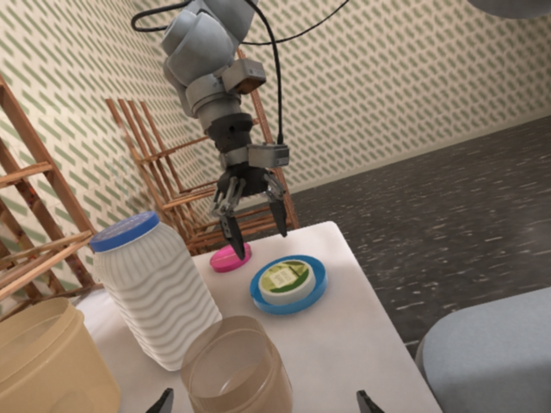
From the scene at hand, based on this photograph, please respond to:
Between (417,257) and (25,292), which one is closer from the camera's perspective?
(25,292)

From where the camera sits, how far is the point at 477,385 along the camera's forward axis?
0.411 metres

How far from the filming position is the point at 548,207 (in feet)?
3.821

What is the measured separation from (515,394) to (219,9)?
69.7 centimetres

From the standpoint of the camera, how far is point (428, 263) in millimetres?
1060

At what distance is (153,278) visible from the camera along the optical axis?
311mm

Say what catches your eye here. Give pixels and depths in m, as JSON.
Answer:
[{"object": "wooden shelf rack", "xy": [56, 180], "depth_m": 0.556}, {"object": "blue jar lid", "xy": [125, 234], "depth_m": 0.297}, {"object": "white ribbed jar", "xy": [159, 257], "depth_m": 0.318}]

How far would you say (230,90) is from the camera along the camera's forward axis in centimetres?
32.3

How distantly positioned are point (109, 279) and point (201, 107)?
24.7cm

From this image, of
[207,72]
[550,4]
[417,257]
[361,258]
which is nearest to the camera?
[550,4]

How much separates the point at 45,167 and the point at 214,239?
2.364 feet

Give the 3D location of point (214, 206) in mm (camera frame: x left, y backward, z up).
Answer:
(80, -327, 0)

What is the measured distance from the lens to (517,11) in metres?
0.202

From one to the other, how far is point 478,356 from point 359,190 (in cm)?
159.5

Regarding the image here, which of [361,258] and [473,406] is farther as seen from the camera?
[361,258]

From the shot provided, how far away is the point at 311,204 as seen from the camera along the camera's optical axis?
201.0 cm

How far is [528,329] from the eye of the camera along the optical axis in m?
0.461

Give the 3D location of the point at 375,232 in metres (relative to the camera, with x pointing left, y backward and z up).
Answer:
(-0.515, -1.377, -0.136)
